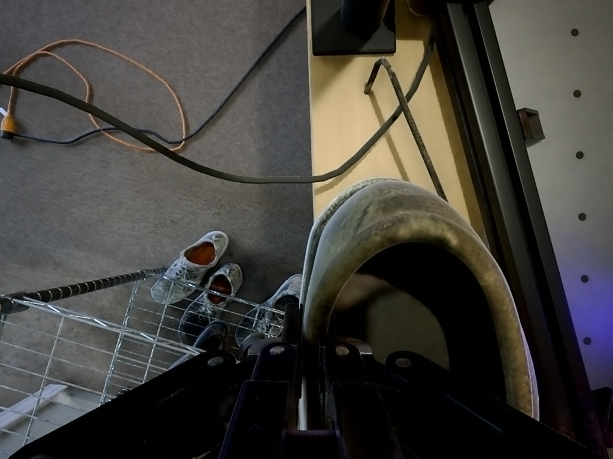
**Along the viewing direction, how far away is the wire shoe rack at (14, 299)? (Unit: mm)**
Close to 518 millimeters.

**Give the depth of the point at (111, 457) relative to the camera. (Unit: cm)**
Looks like 7.3 centimeters.

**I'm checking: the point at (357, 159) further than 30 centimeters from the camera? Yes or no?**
No.

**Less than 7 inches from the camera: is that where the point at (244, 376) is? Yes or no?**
Yes.

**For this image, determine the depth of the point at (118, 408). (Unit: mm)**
The point at (118, 408) sits about 88 millimeters away.

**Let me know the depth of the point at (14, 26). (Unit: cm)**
I'd estimate 111.4 centimeters.

